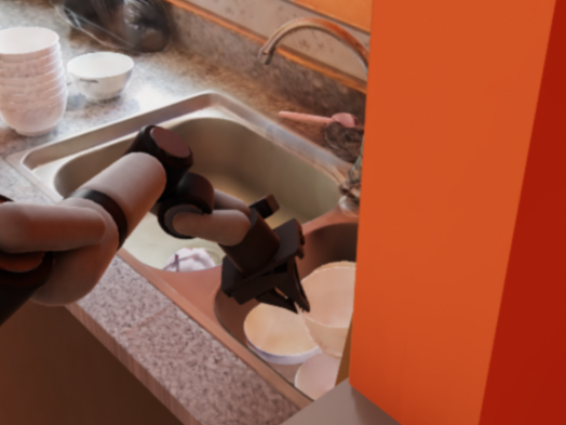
How broad is the white bowl at [103, 88]?
Options: 5 cm | 10 cm | 3 cm | 1 cm

10 cm

Which is closer to the camera if you compare the steel wool scourer and the black plastic bag?
Options: the black plastic bag | the steel wool scourer

the steel wool scourer

Work out how far the white bowl at [103, 88] is from the camera's viewpoint.
Options: 144 cm | 265 cm

144 cm

